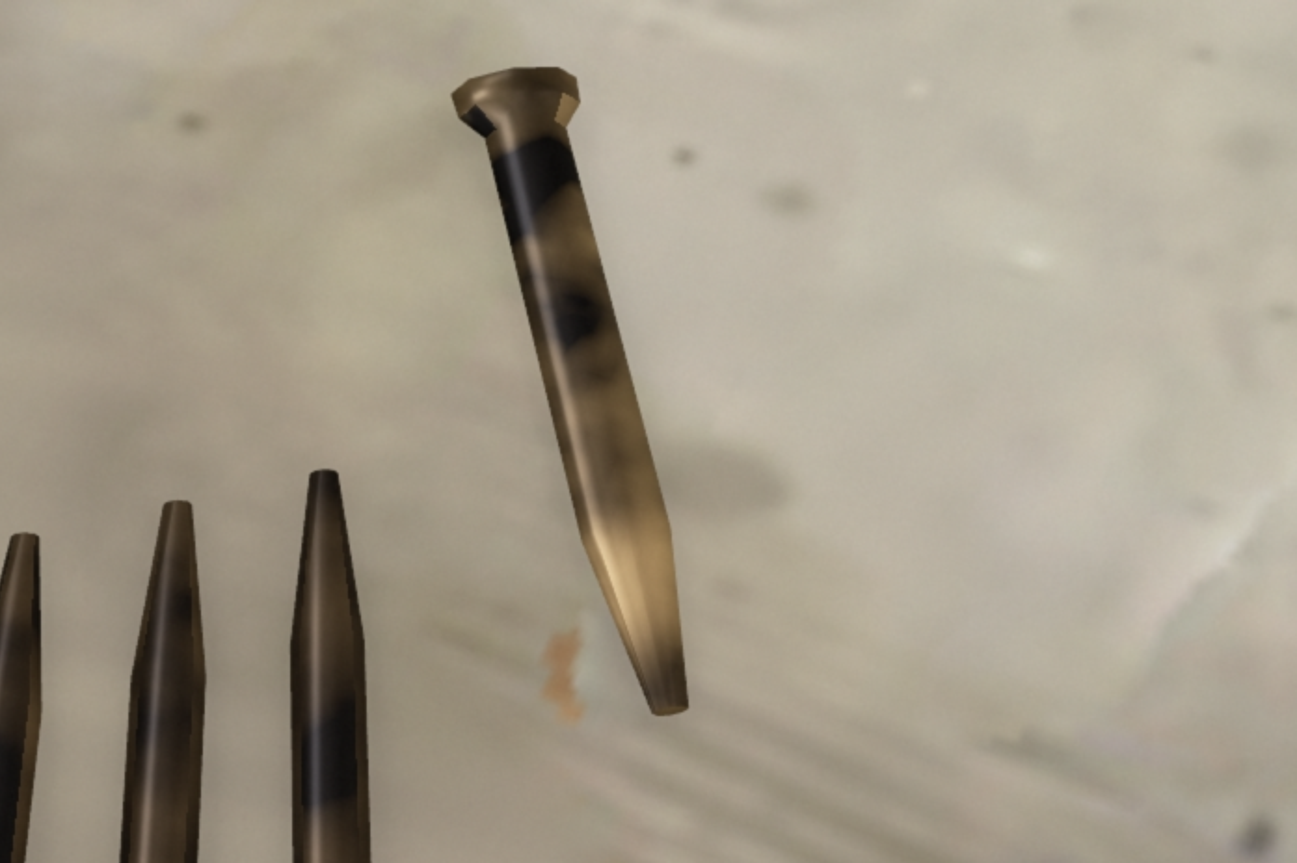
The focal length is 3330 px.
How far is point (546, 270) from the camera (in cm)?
48.2
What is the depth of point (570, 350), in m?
0.47
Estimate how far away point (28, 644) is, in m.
0.44
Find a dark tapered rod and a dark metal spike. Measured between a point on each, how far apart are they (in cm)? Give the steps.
Dark tapered rod: at (319, 653), depth ~ 44.2 cm
Dark metal spike: at (544, 160), depth ~ 49.4 cm
Gap in the image plane ~ 7.6 cm
Depth gap = 49.4 - 44.2 = 5.2 cm
Straight-line distance = sqrt(gap in the image plane**2 + depth gap**2) = sqrt(7.6**2 + 5.2**2) = 9.2 cm
